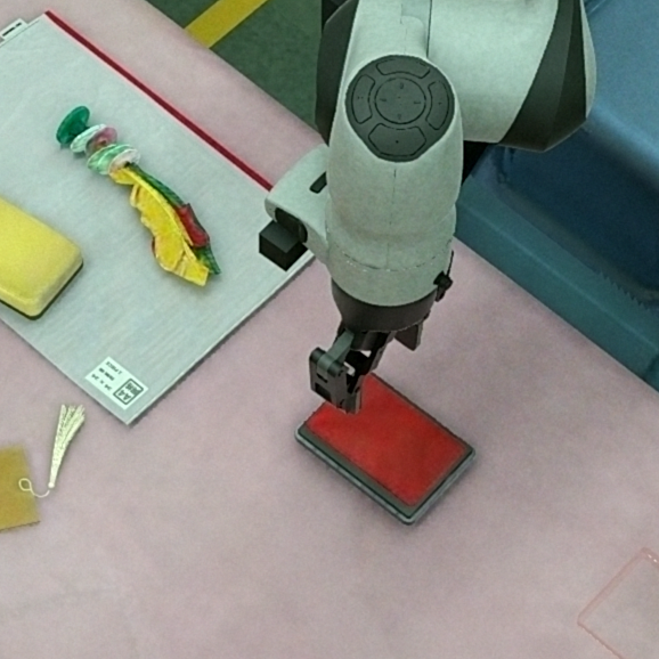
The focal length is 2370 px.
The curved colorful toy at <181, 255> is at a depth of 1.95 m.
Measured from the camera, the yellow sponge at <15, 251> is 1.94 m away.
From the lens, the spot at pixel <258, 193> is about 2.01 m away.
